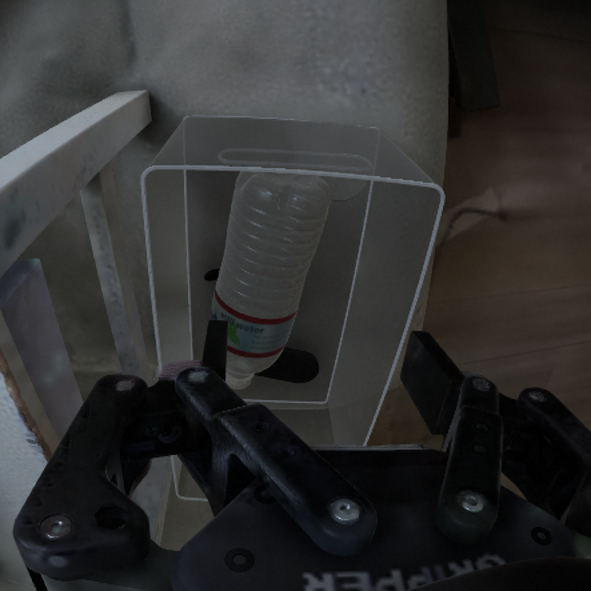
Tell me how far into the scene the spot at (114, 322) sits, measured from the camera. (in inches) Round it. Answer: 11
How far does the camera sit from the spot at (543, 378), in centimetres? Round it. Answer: 116
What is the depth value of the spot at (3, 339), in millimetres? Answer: 115
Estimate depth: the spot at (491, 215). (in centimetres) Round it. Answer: 88
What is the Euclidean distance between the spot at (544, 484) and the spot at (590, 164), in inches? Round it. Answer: 39
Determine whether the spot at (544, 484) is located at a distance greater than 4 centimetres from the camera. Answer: Yes.
